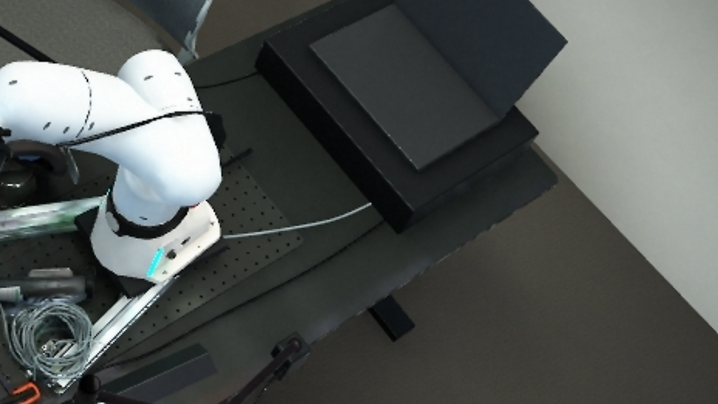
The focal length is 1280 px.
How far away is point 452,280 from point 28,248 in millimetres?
1364

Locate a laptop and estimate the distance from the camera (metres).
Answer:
(485, 51), 2.486 metres

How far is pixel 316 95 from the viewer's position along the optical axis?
7.921 ft

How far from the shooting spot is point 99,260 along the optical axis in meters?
2.107

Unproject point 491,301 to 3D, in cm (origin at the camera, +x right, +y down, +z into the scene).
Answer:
(33.5, 25.1, 324.8)

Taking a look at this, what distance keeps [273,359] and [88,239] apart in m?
0.369

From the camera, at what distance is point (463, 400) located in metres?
3.072

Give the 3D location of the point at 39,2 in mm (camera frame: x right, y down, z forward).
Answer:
(-690, -431, 2732)

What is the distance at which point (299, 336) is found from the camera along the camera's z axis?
2.187m

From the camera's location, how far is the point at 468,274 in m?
3.269

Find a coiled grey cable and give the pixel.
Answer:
[28,336]

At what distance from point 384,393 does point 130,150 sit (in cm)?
139.7

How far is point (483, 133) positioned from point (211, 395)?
0.767m

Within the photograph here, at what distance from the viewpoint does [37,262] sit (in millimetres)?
2132

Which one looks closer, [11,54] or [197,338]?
[197,338]

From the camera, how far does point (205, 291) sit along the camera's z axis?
2204 millimetres

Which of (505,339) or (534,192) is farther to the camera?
(505,339)

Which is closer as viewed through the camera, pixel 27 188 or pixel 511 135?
pixel 27 188

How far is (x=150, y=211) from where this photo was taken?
1.974 m
